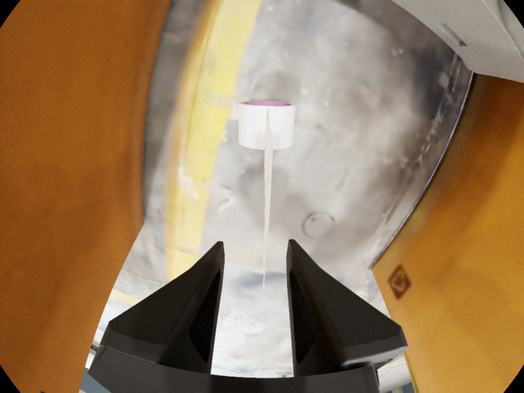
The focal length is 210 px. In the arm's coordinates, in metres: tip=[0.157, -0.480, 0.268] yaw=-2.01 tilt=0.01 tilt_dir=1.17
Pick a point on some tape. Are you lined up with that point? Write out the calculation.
Tape: at (280, 118)
Spot straight below the gripper: (261, 133)
Offset right in the picture ≈ 0.030 m
Offset up in the picture ≈ 0.026 m
Picture right, in the arm's axes = (cos(yaw), sin(yaw)) = (cos(-2.01), sin(-2.01)) = (-0.425, -0.905)
Picture up, in the arm's axes = (-sin(yaw), cos(yaw)) = (0.905, -0.425)
Move = offset right · picture right + offset up · picture up = 0.030 · (-0.425, -0.905) + 0.026 · (0.905, -0.425) = (0.011, -0.038) m
Goal = tip + move = (0.157, -0.480) + (0.011, -0.038) = (0.168, -0.518) m
Length of the move = √(0.011² + (-0.038)²) = 0.040 m
Lined up (within 0.02 m)? 0.040 ≥ 0.02, so no
